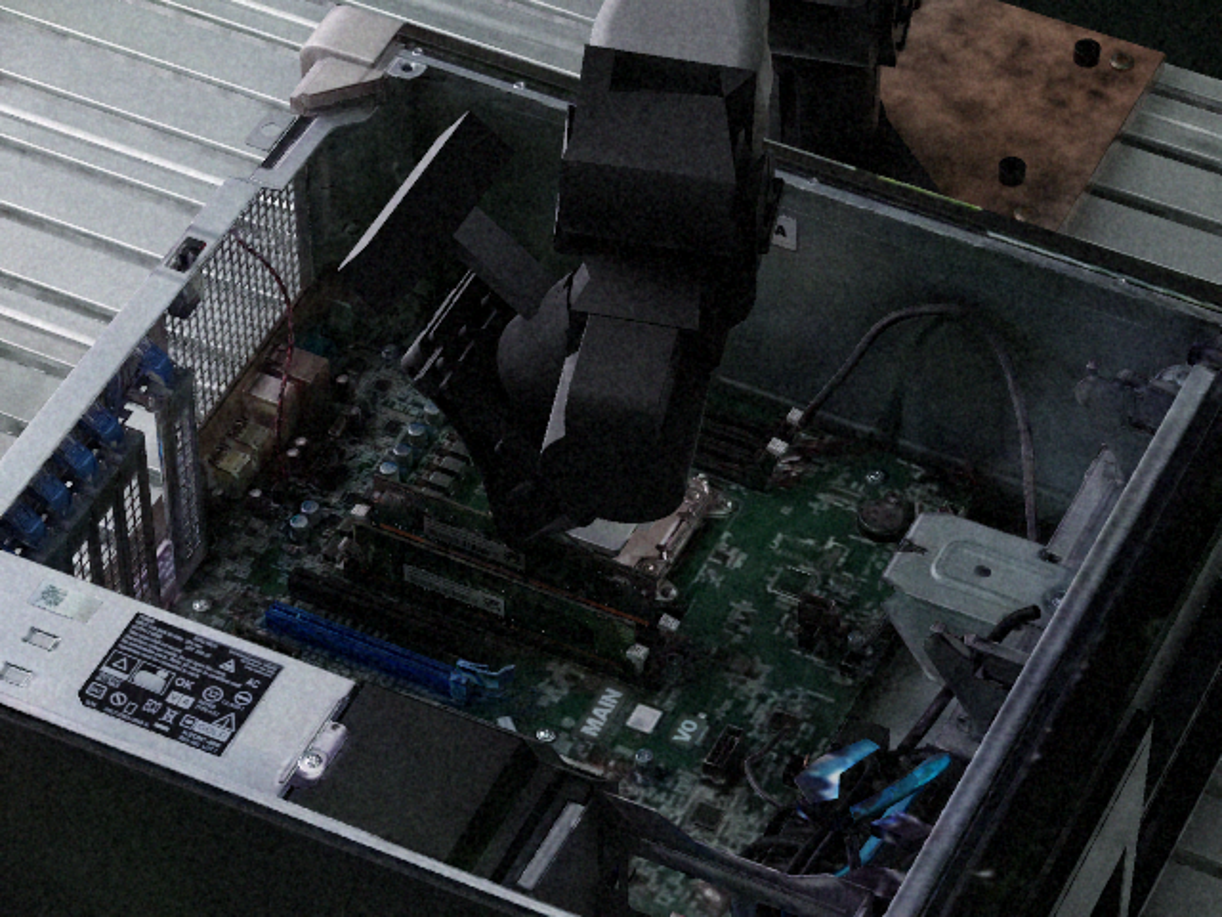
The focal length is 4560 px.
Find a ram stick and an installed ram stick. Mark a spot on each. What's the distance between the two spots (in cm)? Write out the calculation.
Ram stick: at (411, 511), depth ~ 194.4 cm
Installed ram stick: at (478, 583), depth ~ 192.4 cm
Difference across the image ~ 4.2 cm
Depth difference = 194.4 - 192.4 = 2.0 cm
Total distance = sqrt(difference across the image**2 + depth difference**2) = sqrt(4.2**2 + 2.0**2) = 4.7 cm
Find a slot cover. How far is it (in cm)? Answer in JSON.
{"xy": [130, 455], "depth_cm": 186.4}
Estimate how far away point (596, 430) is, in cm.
170.7
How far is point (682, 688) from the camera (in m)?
1.916
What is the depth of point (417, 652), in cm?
193.0
